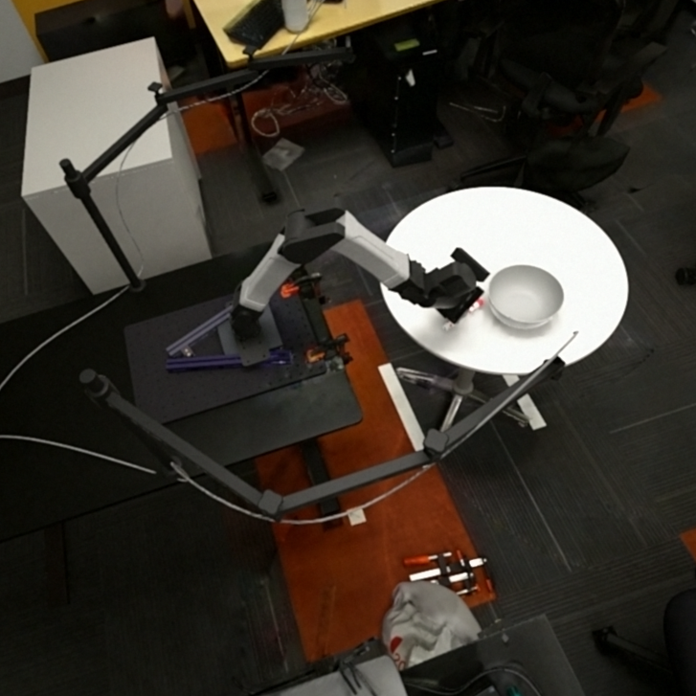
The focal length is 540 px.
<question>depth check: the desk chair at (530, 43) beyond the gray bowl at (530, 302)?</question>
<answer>yes</answer>
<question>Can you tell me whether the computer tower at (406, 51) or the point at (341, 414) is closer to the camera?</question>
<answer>The point at (341, 414) is nearer.</answer>
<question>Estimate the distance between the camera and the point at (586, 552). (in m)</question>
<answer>It's 1.77 m away.</answer>
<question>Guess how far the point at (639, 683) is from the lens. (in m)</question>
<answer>Roughly 1.59 m.</answer>
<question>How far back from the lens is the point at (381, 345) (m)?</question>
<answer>Depth: 2.19 m.</answer>
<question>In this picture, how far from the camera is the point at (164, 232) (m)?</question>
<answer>Maybe 1.96 m.</answer>
